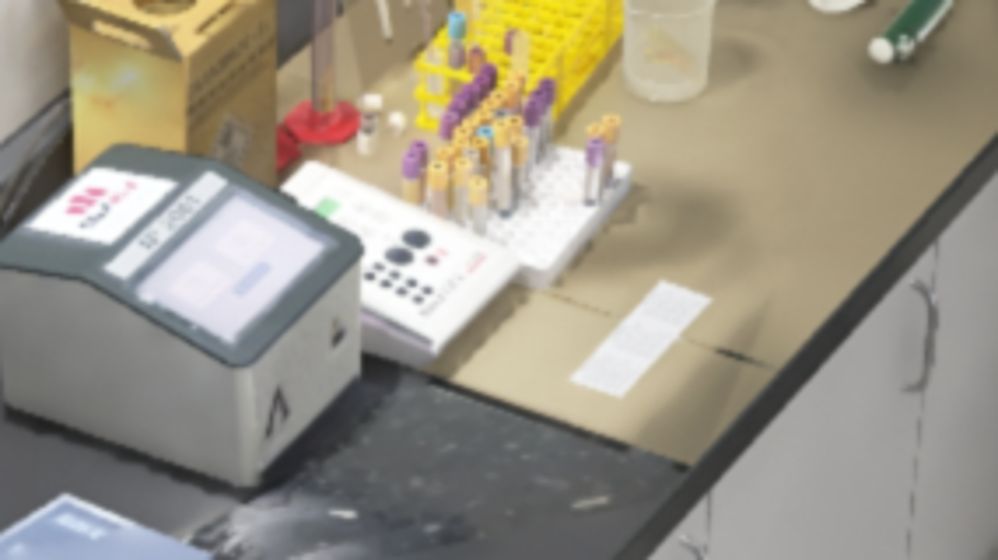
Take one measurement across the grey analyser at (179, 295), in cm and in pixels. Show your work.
Actual size ≈ 24.3 cm
Edges: (126, 447), (225, 165)
Size in pixels = √((225 − 126)² + (447 − 165)²) = 299 px
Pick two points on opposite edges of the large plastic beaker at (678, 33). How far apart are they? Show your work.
Actual size ≈ 7.5 cm
Edges: (624, 33), (709, 33)
Size in pixels = 709 − 624 = 85 px
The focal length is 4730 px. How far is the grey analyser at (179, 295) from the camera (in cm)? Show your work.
Distance = focal length × actual size / size in pixels = 4730 × 24.3 / 299 = 384.4 cm
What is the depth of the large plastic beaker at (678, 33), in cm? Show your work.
Distance = focal length × actual size / size in pixels = 4730 × 7.5 / 85 = 417.4 cm
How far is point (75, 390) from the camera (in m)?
3.751
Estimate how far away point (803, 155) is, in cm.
409.9
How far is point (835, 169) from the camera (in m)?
4.082
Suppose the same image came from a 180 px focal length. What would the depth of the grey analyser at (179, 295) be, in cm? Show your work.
Distance = focal length × actual size / size in pixels = 180 × 24.3 / 299 = 14.6 cm
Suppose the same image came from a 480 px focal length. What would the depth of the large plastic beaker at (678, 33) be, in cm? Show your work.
Distance = focal length × actual size / size in pixels = 480 × 7.5 / 85 = 42.4 cm
